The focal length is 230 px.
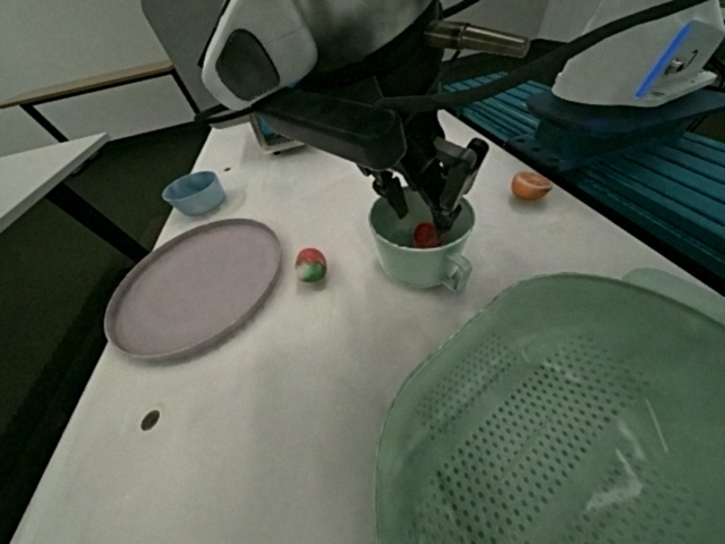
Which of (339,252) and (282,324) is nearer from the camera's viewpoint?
(282,324)

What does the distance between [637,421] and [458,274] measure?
199mm

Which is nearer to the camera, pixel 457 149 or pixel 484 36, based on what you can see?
pixel 484 36

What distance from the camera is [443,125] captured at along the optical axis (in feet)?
2.024

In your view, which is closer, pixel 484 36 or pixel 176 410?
pixel 484 36

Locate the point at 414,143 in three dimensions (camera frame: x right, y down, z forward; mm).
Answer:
(37, -92, 165)

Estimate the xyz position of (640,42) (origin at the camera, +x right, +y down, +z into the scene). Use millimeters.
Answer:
(384, -316, 319)

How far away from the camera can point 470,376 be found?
0.227 metres

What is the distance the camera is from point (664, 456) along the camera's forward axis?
0.570ft

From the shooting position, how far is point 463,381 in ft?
0.737

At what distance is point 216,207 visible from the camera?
50.6 cm

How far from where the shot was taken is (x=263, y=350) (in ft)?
0.946

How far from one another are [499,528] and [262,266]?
38.9 cm

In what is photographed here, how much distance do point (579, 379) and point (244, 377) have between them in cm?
34.8

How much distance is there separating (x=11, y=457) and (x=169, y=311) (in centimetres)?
146.9

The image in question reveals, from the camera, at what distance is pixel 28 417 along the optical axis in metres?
1.037

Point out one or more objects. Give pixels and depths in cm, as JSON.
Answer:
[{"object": "purple round plate", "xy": [188, 315], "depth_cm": 33.4}, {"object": "blue bowl", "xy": [192, 192], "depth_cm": 54.0}]

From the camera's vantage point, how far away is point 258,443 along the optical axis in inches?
8.99
